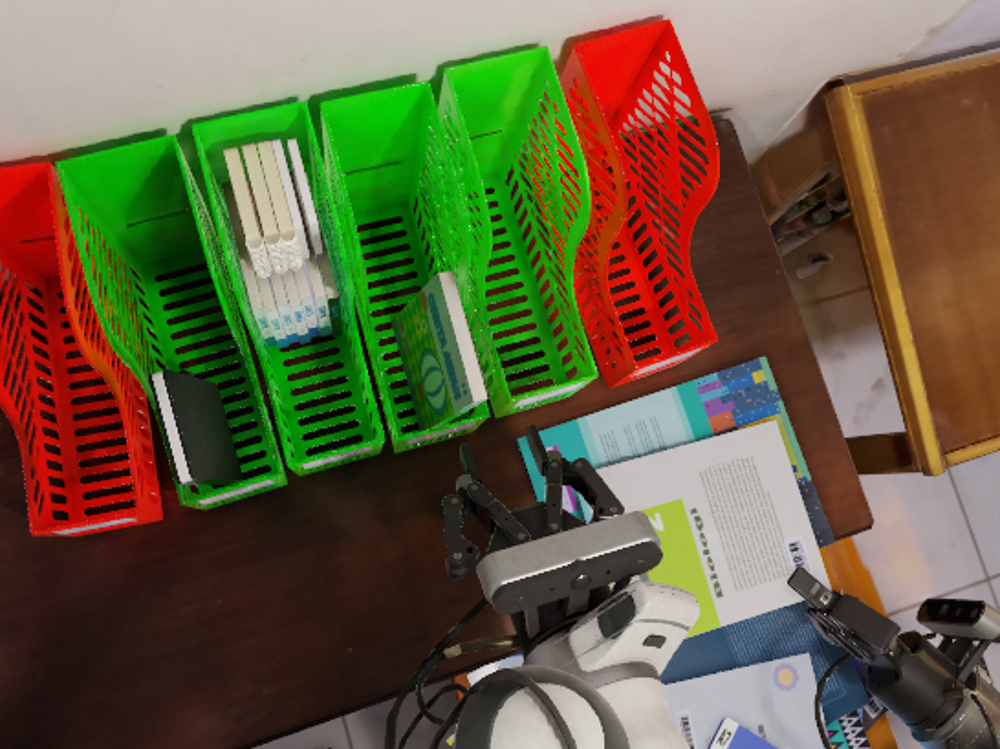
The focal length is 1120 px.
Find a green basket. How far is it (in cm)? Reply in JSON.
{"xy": [132, 169], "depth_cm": 83.6}
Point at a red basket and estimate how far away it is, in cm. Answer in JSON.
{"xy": [605, 63], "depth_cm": 92.8}
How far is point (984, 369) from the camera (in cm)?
122.9
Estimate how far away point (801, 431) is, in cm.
113.8
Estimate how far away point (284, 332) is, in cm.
101.2
